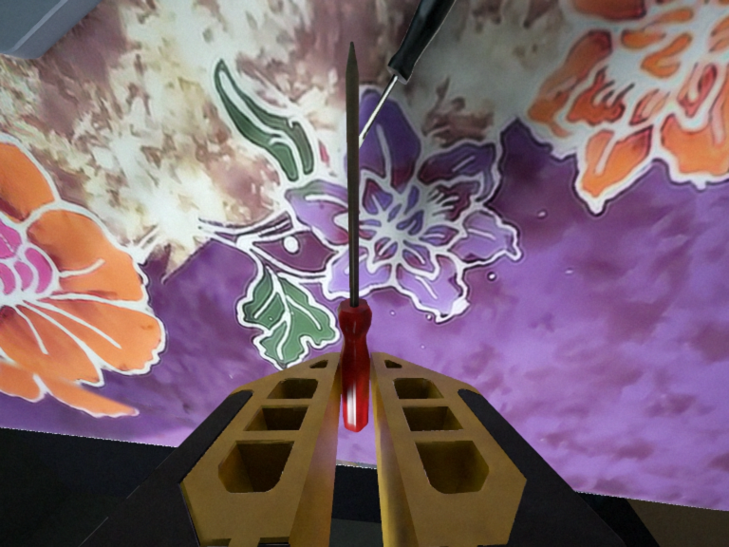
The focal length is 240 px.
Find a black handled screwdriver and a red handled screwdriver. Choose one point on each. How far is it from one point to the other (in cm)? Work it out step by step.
Black handled screwdriver: at (423, 24), depth ≈ 7.6 cm
Red handled screwdriver: at (354, 348), depth ≈ 7.7 cm
Gap across the image ≈ 10.4 cm
Depth gap = 7.7 − 7.6 = 0.1 cm
Distance = √(gap across the image² + depth gap²) = √(10.4² + 0.1²) = 10.4 cm
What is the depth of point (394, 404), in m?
0.057
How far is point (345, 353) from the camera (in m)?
0.079
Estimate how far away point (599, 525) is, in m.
0.031
